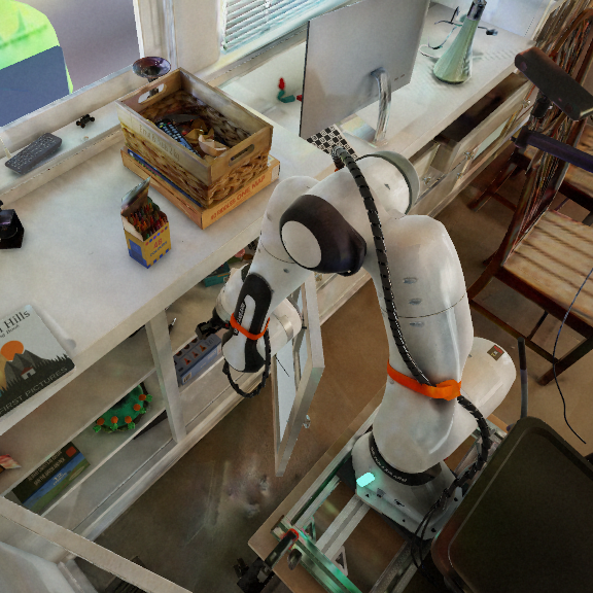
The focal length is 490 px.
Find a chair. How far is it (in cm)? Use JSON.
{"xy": [566, 255], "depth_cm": 190.1}
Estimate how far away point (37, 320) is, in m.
0.950
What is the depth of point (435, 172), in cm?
219.4
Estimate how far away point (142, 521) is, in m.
1.761
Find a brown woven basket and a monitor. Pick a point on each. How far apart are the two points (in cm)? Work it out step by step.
Brown woven basket: at (141, 138), depth: about 108.7 cm
Monitor: at (342, 64), depth: about 134.8 cm
Offset across the image: about 57.9 cm
Depth offset = 134.8 - 108.7 = 26.1 cm
Straight-line distance = sqrt(offset across the image^2 + depth offset^2) = sqrt(57.9^2 + 26.1^2) = 63.5 cm
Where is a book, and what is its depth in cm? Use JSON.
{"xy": [28, 364], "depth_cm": 89.6}
